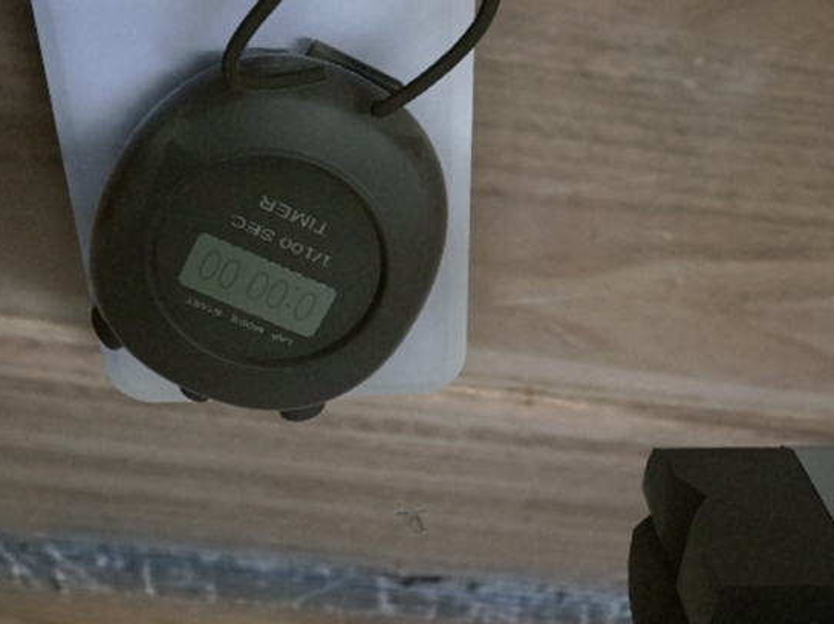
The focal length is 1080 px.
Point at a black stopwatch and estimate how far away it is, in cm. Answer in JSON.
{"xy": [282, 300], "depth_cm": 19.6}
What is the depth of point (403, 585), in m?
0.302
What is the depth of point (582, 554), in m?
0.296
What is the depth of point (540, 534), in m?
0.292
